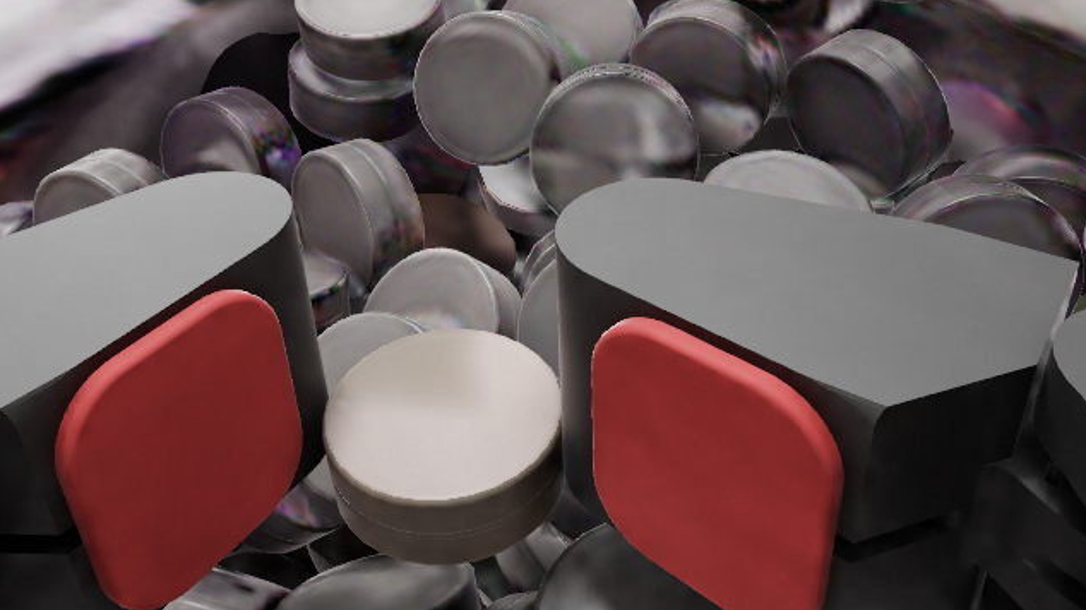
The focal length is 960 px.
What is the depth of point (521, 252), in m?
0.25
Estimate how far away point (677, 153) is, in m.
0.19
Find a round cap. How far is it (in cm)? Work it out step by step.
Location: (413, 436)
Opposite edges: (325, 453), (561, 441)
Span in pixels = √((561 - 325)² + (453 - 441)²) = 236 px
Actual span ≈ 3.1 cm
Distance = focal length × actual span / span in pixels = 960 × 3.1 / 236 = 12.6 cm
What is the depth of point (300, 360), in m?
0.13
